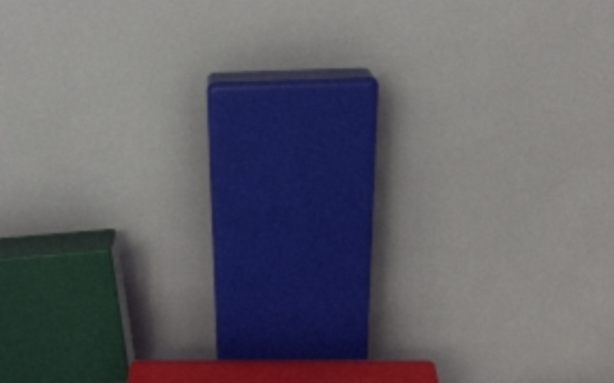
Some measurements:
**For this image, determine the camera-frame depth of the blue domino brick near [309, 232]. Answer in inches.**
approximately 4.3in

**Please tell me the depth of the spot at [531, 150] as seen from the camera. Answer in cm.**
approximately 11.7cm

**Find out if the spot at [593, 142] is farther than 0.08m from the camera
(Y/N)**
Y

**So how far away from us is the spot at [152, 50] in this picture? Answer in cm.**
approximately 10.6cm

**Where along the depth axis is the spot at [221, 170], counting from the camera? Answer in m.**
approximately 0.105m

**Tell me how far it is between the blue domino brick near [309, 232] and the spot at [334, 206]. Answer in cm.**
approximately 0.5cm

